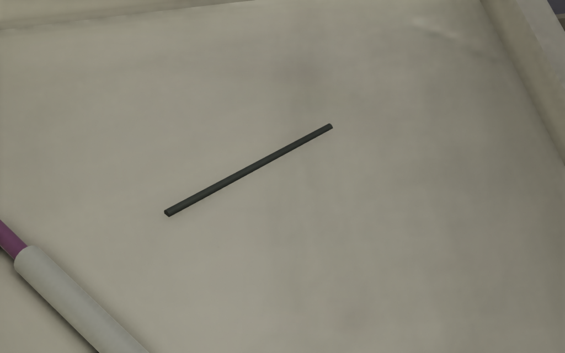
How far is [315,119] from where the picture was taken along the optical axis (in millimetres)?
481

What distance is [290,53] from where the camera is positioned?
0.505m

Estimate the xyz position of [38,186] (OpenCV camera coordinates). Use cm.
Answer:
(-6.4, 0.3, 46.0)

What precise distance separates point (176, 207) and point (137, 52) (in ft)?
0.234

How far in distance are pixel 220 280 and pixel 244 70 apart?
87 mm

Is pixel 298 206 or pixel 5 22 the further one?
pixel 5 22

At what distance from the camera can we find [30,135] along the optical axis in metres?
0.477

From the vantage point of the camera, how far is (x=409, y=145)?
1.551 feet

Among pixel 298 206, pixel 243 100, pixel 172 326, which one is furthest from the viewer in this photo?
pixel 243 100

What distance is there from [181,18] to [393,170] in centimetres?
9.3

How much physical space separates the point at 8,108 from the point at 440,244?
0.129m

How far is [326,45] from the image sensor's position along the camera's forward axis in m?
0.508

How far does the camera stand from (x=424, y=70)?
0.499 m

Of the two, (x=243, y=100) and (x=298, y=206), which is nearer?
(x=298, y=206)

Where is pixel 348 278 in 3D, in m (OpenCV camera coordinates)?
(0.016, 0.025, 0.433)

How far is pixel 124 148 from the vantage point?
472 millimetres

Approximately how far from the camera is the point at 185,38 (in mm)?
511

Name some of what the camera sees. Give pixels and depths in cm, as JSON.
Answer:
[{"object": "white pen", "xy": [91, 329], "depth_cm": 41.0}, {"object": "thin grey rod", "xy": [184, 204], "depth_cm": 45.2}]
